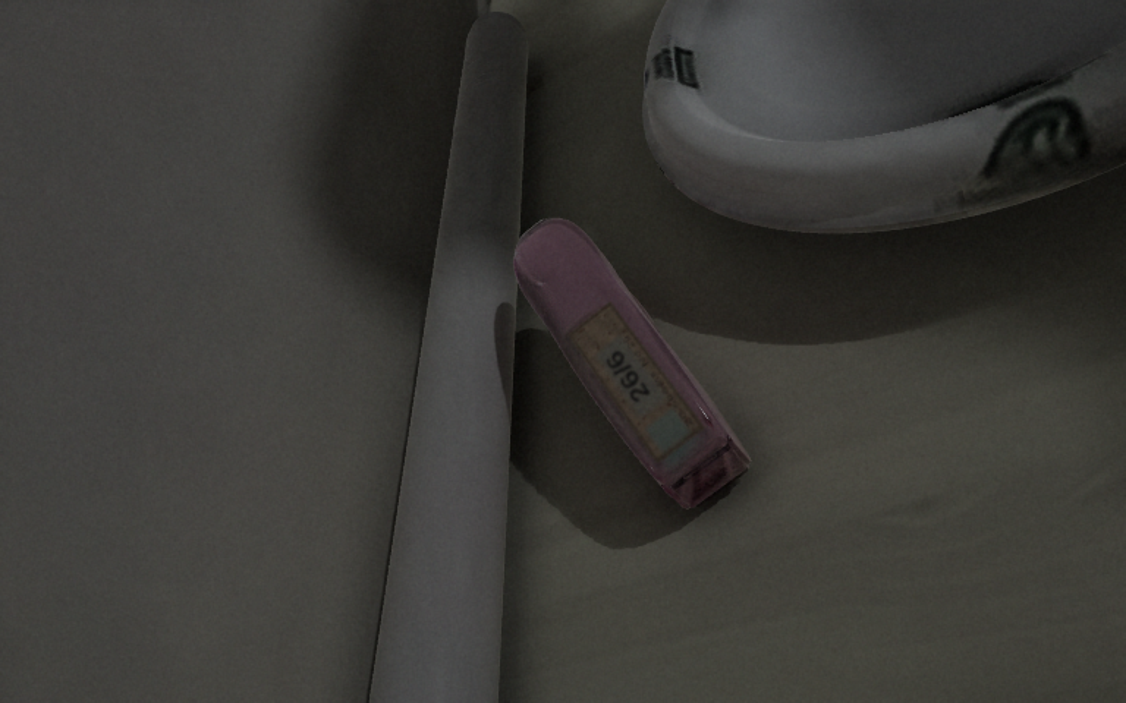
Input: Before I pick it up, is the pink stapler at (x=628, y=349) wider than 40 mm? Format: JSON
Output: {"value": false}
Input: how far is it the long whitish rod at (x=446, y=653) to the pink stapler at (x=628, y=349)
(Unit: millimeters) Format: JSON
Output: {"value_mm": 94}
